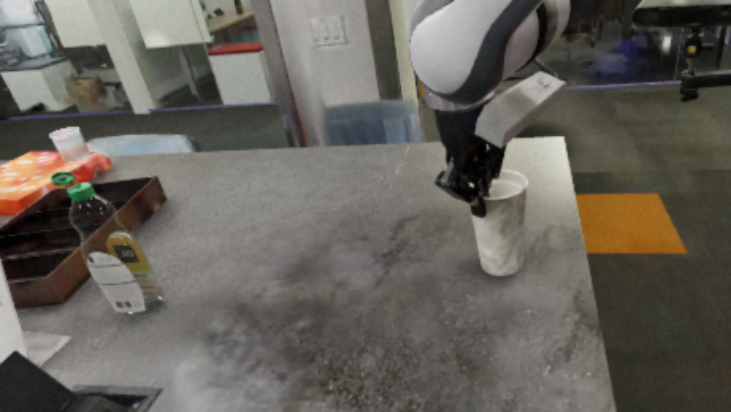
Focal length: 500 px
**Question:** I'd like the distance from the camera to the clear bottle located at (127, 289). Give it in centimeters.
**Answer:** 80.0

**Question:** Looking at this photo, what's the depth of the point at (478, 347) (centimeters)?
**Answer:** 63.4

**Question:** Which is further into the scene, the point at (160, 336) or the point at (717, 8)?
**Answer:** point at (160, 336)

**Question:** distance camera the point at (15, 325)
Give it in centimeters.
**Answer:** 73.7

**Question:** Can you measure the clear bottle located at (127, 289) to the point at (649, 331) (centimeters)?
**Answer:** 180.3

